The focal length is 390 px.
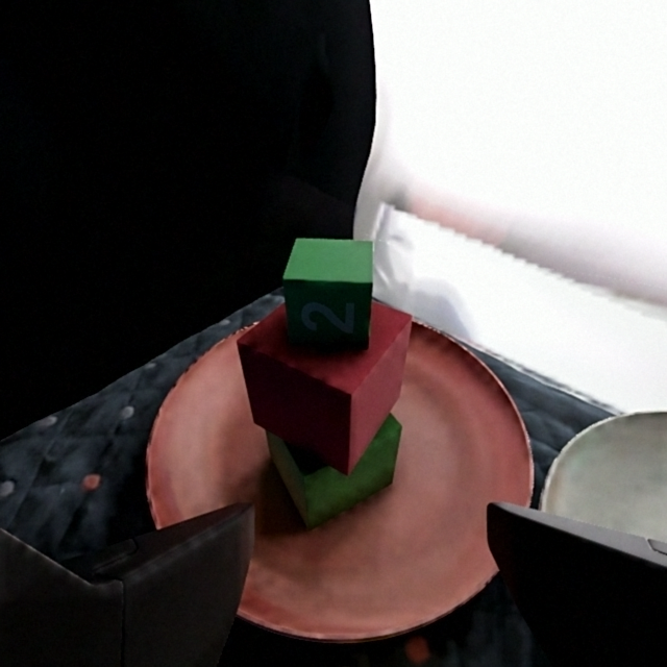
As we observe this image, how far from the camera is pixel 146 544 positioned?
2.28 inches

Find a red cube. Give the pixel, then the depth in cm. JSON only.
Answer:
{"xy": [302, 404], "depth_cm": 14.3}

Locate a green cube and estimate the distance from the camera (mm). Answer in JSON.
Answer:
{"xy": [299, 468], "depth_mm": 158}

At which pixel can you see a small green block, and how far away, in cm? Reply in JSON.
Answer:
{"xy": [318, 266], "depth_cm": 12.8}

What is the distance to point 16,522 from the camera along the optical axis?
0.199 meters

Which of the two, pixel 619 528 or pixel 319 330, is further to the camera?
pixel 619 528

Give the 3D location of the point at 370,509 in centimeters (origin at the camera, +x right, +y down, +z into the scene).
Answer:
(1.9, 8.8, 19.5)

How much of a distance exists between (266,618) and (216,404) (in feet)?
0.407

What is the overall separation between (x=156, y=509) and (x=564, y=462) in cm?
19.7

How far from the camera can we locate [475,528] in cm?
18.1

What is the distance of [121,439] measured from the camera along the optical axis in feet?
0.774

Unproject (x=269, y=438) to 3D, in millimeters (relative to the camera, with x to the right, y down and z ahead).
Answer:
(-33, 54, 201)

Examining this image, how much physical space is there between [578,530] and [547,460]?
0.181 metres

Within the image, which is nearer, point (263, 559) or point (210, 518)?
point (210, 518)

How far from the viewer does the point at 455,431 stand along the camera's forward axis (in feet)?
0.752

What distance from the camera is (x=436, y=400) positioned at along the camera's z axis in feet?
0.813

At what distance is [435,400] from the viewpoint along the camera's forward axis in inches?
9.76

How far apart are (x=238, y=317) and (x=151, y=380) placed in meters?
0.087

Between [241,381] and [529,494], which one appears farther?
[241,381]

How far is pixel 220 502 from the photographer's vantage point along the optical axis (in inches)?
7.76
